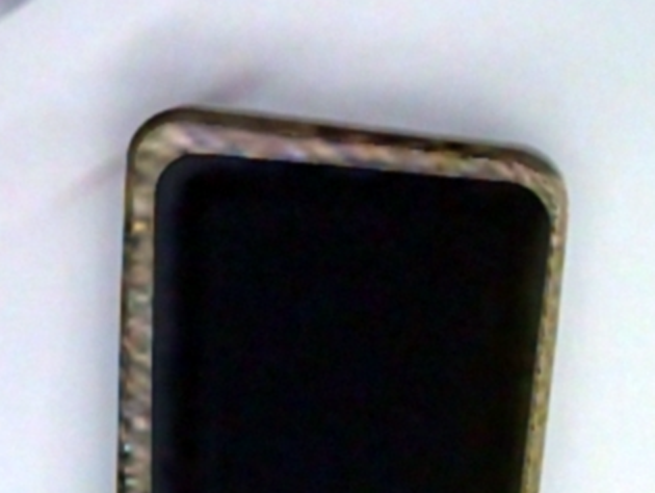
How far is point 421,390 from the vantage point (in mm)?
219

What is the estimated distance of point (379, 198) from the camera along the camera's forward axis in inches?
8.32

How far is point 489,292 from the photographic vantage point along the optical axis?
0.21 metres

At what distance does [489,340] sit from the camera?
0.709 feet

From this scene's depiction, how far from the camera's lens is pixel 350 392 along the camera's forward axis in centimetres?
21.9

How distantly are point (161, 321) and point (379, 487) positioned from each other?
47mm

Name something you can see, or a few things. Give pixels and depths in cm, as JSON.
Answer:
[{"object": "black phone", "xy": [298, 354], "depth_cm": 21.8}]

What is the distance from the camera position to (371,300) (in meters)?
0.21

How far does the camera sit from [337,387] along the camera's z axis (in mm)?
219

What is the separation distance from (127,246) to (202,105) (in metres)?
0.03

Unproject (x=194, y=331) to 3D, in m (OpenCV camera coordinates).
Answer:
(-0.022, 0.014, 0.218)

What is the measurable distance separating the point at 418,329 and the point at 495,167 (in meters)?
0.03

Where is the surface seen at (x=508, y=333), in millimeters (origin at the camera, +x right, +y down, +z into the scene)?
(30, 15, 216)

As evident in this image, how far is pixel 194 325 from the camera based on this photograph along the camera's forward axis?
218 mm
